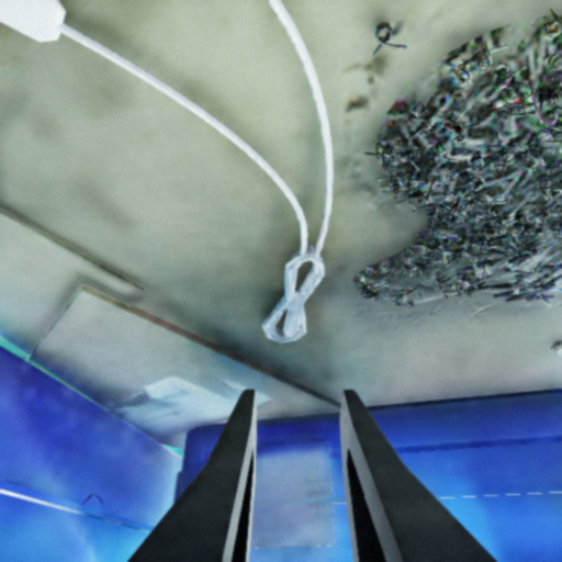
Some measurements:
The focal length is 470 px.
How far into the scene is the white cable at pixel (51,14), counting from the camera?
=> 8.1 cm
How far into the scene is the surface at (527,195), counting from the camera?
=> 11.0 cm
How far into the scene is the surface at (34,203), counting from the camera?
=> 12.3 cm
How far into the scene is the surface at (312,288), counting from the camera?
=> 14.3 cm
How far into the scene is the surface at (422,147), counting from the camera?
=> 10.4 cm
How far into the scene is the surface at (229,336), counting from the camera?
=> 17.9 cm
